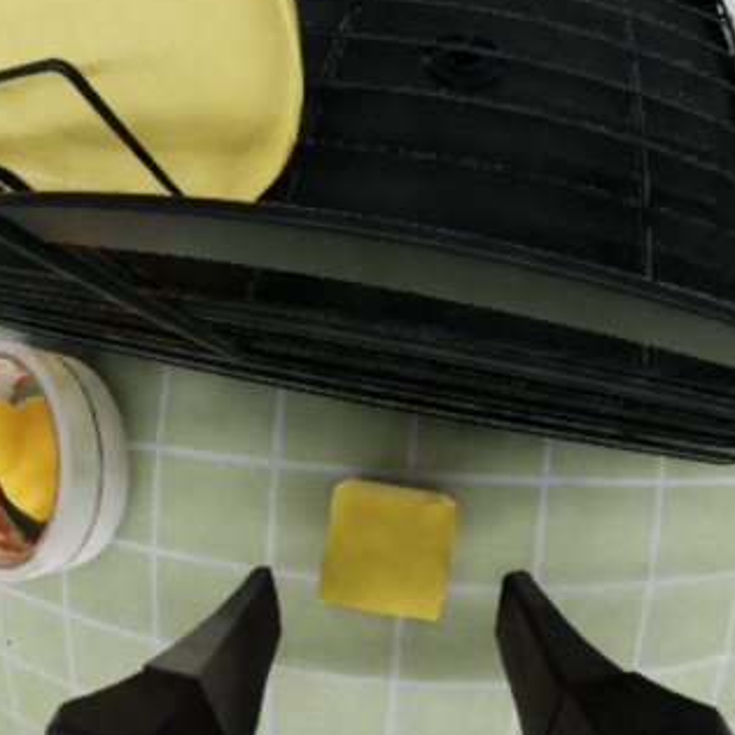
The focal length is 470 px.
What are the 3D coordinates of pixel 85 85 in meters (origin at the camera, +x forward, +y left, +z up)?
(0.080, 0.064, 0.062)

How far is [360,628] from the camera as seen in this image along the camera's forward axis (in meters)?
0.151

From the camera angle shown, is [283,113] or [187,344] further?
[187,344]

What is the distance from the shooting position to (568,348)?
5.87 inches

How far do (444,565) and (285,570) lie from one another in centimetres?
6.4

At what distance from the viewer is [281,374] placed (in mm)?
155

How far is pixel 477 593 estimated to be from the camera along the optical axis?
14.9 cm

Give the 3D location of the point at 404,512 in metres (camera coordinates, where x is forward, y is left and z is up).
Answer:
(0.123, -0.010, -0.039)

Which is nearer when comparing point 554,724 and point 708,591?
point 554,724

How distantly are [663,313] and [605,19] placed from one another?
0.243 m

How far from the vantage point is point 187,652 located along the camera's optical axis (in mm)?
75

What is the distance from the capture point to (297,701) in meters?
0.147

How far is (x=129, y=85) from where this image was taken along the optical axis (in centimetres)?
11.1

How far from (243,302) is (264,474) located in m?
0.064

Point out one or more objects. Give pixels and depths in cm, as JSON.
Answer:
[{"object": "yellow block", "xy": [388, 568], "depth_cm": 12.1}, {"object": "black dish rack", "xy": [430, 262], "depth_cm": 3.9}]

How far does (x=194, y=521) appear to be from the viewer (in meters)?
0.162

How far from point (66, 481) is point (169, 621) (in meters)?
0.069
